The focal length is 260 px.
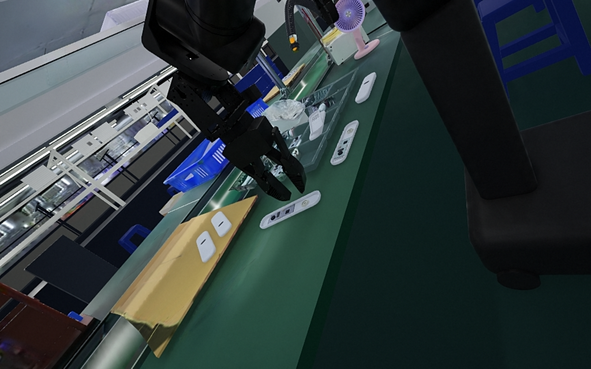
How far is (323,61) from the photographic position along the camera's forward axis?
5.659 ft

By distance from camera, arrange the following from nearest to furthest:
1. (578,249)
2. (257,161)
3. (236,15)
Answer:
(236,15), (257,161), (578,249)

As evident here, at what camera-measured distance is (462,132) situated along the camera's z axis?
0.69 m

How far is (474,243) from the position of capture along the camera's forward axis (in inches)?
30.40

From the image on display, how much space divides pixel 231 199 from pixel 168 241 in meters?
0.24

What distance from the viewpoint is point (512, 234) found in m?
0.70

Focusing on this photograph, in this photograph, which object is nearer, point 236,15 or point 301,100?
point 236,15

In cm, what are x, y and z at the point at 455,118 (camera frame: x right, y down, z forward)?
(40.5, -16.8, 66.9)

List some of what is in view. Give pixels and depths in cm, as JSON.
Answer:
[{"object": "tan cardboard sheet", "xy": [142, 302], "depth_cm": 63.4}, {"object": "blue plastic basket", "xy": [182, 171], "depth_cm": 118.6}, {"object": "white remote case", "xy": [315, 199], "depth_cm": 49.5}]

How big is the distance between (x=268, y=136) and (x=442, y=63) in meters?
0.46

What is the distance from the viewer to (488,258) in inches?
30.33

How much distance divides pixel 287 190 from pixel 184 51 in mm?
280

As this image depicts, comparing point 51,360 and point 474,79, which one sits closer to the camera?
point 474,79

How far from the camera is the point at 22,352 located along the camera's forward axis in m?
0.69

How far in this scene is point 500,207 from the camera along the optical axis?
76.6cm

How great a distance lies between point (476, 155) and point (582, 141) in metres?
0.33

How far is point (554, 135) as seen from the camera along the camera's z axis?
0.82m

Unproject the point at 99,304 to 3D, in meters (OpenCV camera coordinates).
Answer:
(-0.663, 0.405, 0.892)
